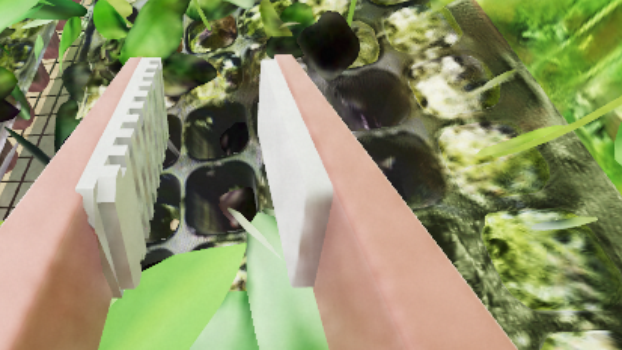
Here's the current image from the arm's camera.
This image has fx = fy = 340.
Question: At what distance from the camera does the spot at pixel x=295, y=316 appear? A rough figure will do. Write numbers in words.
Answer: Seven centimetres

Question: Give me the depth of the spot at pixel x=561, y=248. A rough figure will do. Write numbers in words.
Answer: Sixteen centimetres

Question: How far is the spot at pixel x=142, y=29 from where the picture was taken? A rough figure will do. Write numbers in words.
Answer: Thirteen centimetres

